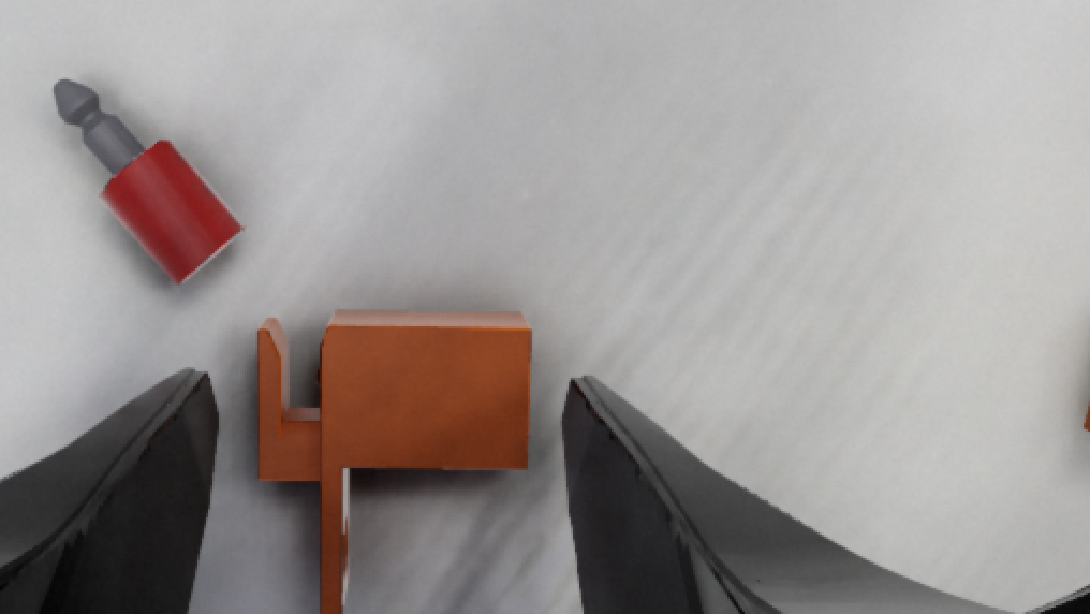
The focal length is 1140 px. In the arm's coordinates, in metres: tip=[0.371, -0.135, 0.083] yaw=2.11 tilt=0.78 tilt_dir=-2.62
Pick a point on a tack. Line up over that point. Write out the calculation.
Tack: at (181, 213)
Going straight down, the gripper lands at: (387, 351)
Offset right in the image ~ -0.028 m
Offset up in the image ~ 0.019 m
Image right, in the arm's axes = (cos(yaw), sin(yaw)) = (cos(2.11), sin(2.11)) = (-0.513, 0.858)
Image up, in the arm's axes = (-sin(yaw), cos(yaw)) = (-0.858, -0.513)
Move = offset right * image right + offset up * image up = -0.028 * (-0.513, 0.858) + 0.019 * (-0.858, -0.513) = (-0.002, -0.034) m
Target = tip + move = (0.371, -0.135) + (-0.002, -0.034) = (0.369, -0.169) m
Distance to move = sqrt((-0.002)**2 + (-0.034)**2) = 0.034 m
Lined up to begin with (within 0.02 m)? 0.034 >= 0.02, so no
